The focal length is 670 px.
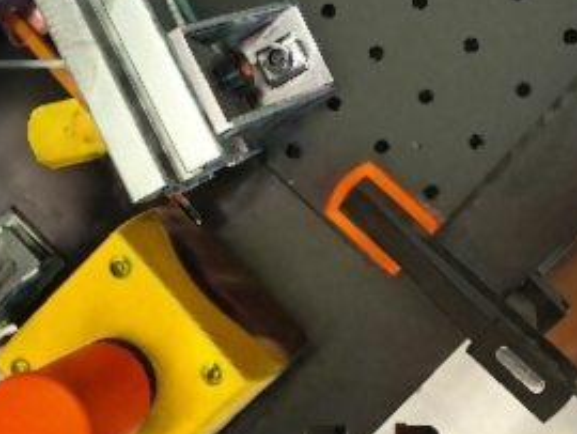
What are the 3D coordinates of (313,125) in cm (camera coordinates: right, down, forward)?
(1.0, -3.6, 26.3)

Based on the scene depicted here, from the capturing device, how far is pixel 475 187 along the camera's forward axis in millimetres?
246

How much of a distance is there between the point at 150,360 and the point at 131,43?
109 millimetres

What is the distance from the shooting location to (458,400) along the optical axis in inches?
40.27

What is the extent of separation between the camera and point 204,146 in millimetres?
234

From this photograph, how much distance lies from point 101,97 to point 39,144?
8.1 centimetres

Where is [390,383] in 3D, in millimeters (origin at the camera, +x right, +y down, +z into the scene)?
(42, 66, 278)

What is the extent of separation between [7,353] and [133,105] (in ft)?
0.33

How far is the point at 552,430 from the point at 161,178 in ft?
3.01

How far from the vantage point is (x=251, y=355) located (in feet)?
0.81

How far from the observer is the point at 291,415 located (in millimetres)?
294

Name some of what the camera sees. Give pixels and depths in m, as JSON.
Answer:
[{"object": "yellow box", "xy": [135, 426], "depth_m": 0.232}]

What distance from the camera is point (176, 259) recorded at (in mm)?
256

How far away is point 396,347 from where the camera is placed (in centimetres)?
27.5

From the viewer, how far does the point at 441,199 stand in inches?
9.86
